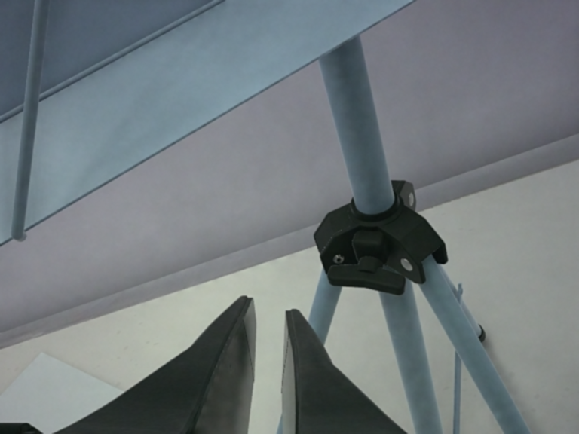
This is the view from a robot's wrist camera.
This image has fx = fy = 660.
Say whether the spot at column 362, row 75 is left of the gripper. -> Nope.
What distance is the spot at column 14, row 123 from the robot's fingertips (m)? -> 0.086 m.
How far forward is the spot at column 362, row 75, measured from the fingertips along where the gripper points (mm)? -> 141 mm.
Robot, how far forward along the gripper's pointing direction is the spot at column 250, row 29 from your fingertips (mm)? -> 80 mm.
